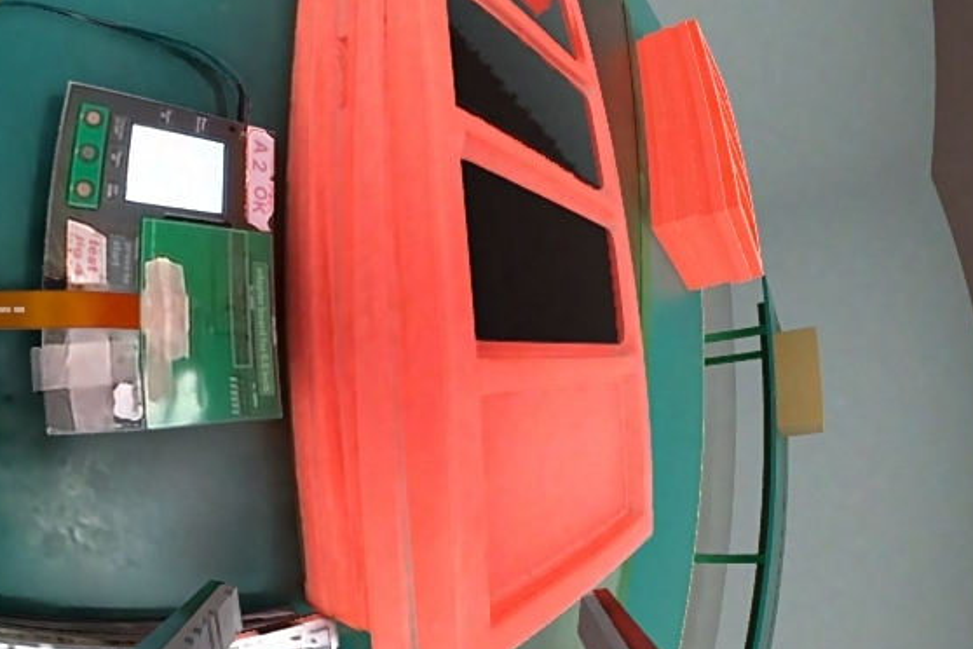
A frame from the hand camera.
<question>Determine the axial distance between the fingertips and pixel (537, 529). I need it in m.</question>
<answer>approximately 0.124 m</answer>
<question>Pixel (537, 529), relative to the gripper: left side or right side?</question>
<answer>right</answer>
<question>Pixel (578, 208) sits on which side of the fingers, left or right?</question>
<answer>right</answer>
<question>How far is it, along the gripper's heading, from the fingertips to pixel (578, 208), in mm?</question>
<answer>approximately 185 mm</answer>
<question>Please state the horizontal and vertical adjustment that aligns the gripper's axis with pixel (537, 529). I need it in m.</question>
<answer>right 0.055 m, then down 0.028 m</answer>
